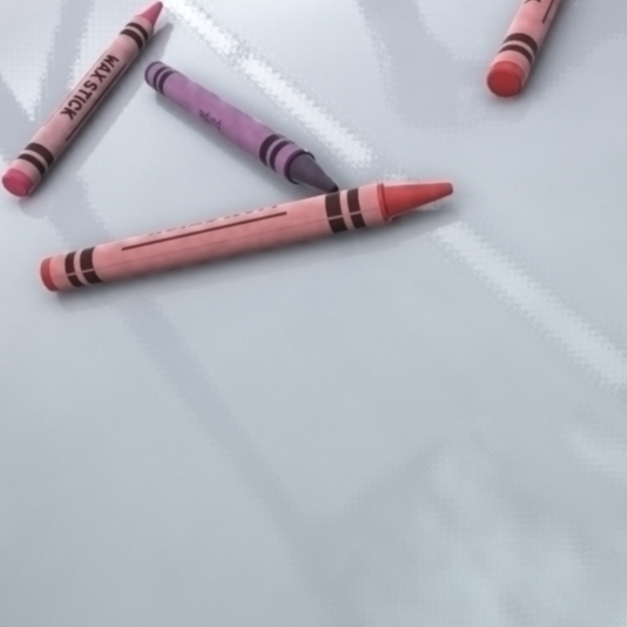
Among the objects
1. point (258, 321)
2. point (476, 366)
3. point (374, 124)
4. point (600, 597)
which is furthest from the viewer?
point (374, 124)

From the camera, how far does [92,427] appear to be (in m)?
0.152

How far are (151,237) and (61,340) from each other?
29 millimetres

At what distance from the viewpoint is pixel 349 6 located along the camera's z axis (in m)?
0.231

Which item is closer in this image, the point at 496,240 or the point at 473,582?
the point at 473,582

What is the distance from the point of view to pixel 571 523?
111 millimetres

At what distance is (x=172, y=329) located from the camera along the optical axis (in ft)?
0.533

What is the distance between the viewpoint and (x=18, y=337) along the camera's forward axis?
177 mm

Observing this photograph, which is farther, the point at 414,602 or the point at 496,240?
the point at 496,240

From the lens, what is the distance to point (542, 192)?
0.154m

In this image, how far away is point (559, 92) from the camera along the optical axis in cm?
17.3

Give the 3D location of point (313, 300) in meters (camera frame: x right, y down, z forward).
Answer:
(0.000, -0.002, 0.155)

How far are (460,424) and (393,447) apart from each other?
1.1cm

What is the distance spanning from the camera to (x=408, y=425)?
129 mm

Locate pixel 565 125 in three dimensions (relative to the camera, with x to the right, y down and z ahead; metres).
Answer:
(0.053, -0.039, 0.165)

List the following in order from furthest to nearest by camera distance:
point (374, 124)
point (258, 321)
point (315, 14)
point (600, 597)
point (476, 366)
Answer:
point (315, 14) → point (374, 124) → point (258, 321) → point (476, 366) → point (600, 597)

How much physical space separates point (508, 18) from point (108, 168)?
11.1 cm

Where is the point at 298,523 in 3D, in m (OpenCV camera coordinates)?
(-0.002, 0.032, 0.124)

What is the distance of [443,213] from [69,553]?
3.66 inches

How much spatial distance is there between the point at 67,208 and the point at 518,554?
14.6 cm

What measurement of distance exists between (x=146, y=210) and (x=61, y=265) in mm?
27

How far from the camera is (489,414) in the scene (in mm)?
126
